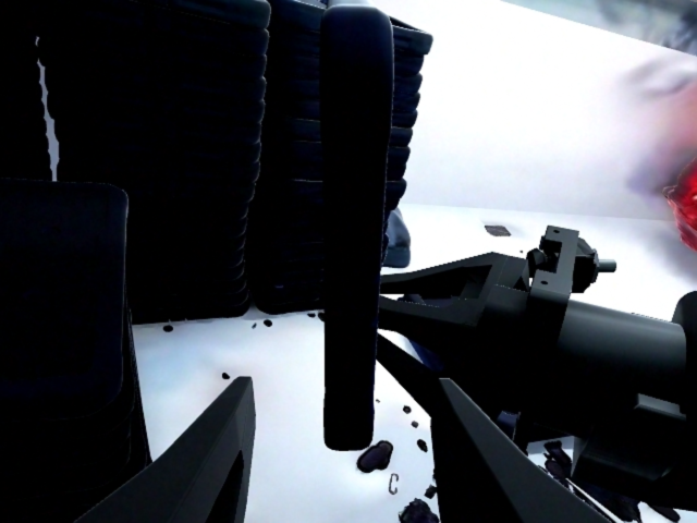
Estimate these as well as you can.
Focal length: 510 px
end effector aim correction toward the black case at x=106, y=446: left: 0.111 m, down: 0.113 m
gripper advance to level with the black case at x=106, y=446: 0.082 m
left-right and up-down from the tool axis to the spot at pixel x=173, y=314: left: 0.163 m, down: 0.208 m
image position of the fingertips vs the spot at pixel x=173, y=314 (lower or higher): lower
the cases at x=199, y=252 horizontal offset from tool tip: left: 0.128 m
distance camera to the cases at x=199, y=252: 0.452 m
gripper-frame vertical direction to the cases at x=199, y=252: down
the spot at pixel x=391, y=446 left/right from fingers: right: 0.038 m
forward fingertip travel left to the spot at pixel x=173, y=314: 0.315 m
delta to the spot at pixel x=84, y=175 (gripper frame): left: 0.188 m, down: 0.052 m, forward: 0.271 m
